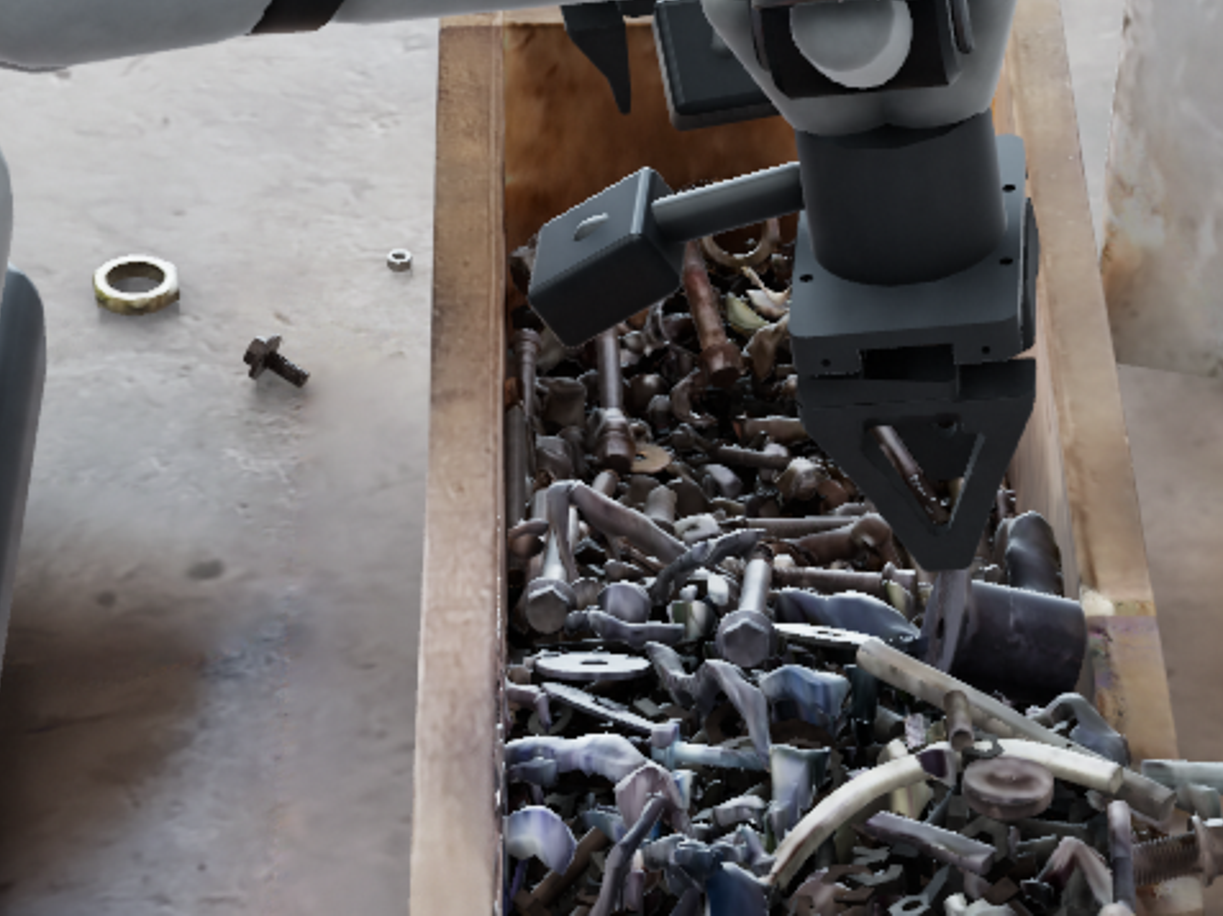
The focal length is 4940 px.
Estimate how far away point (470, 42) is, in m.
1.880
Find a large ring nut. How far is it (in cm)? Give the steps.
Position in the image: (134, 304)
Edges: (92, 286), (178, 286)
Apparent size = 178 - 92 = 86 px
Physical size ~ 3.6 cm
Distance from the camera = focal length * physical size / apparent size = 4940 * 3.6 / 86 = 206.8 cm
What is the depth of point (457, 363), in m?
1.706
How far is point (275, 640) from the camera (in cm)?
188.9
